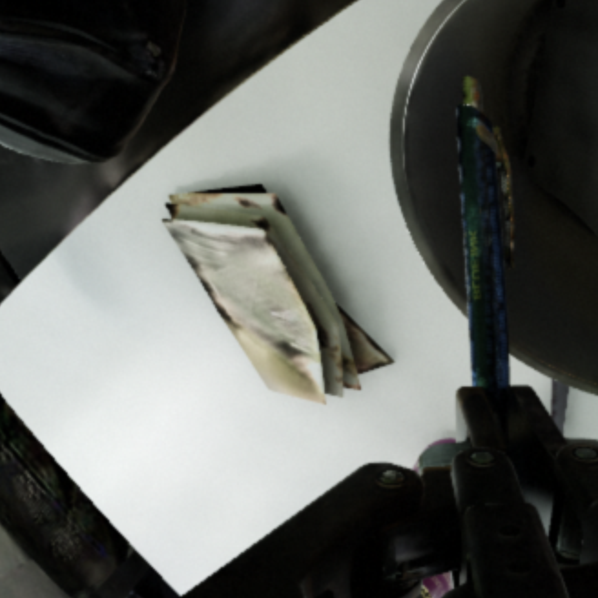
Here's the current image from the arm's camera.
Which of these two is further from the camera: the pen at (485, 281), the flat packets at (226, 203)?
The flat packets.
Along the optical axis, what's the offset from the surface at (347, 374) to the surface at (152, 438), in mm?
Approx. 271 mm.
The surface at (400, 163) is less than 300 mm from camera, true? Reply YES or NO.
YES.
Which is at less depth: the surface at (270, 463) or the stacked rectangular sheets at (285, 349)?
The stacked rectangular sheets at (285, 349).
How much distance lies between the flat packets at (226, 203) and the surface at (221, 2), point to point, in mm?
Approx. 297 mm.
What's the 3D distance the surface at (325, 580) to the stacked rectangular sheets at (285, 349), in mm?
Approx. 371 mm.
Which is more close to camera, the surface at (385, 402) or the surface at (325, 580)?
The surface at (325, 580).
